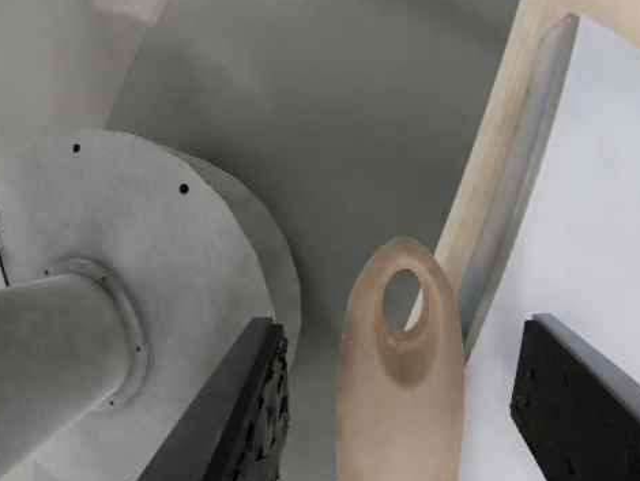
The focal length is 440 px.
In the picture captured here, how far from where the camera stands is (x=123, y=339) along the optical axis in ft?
1.478

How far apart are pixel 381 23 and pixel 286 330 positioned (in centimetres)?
54.0

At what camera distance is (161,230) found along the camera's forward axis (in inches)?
18.38

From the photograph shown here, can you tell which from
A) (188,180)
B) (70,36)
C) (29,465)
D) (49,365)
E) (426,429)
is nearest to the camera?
(426,429)

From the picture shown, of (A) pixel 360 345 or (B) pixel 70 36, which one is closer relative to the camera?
(A) pixel 360 345

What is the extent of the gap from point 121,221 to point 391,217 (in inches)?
16.73

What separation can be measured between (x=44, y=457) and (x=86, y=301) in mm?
314

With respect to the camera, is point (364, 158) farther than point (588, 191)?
Yes

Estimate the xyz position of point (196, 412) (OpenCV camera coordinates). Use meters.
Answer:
(-0.015, 0.021, 0.049)

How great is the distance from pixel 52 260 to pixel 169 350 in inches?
7.61

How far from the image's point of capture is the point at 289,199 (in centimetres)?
72.7

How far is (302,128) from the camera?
71.9 centimetres

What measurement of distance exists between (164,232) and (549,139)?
17.41 inches

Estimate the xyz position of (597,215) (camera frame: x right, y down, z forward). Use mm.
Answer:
(64, -6, 86)

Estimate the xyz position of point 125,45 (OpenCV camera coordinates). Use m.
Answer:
(-0.385, -0.379, 0.740)

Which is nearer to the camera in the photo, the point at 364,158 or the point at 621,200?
the point at 621,200

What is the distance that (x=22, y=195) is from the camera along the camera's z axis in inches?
18.93

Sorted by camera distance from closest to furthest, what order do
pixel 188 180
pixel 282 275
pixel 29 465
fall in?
1. pixel 188 180
2. pixel 282 275
3. pixel 29 465

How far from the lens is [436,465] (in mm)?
77

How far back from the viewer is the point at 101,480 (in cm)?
49.6

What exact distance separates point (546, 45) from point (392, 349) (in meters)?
0.088

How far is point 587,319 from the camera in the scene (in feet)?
0.288

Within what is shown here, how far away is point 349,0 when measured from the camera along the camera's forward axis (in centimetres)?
70.0
